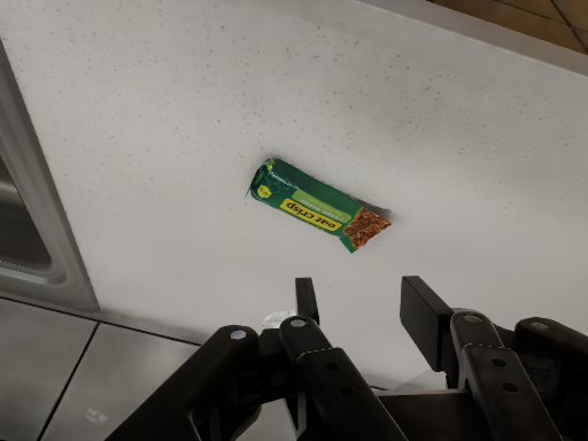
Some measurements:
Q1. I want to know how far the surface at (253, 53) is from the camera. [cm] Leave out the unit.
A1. 26.0

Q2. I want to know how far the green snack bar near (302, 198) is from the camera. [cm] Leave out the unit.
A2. 32.8

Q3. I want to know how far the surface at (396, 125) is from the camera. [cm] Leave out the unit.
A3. 28.6

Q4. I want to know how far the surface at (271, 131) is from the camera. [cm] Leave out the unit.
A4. 30.8

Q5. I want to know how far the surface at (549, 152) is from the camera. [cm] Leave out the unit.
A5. 28.3

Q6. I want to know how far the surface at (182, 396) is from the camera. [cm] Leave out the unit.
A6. 8.6

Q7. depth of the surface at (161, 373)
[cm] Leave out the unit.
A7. 65.7

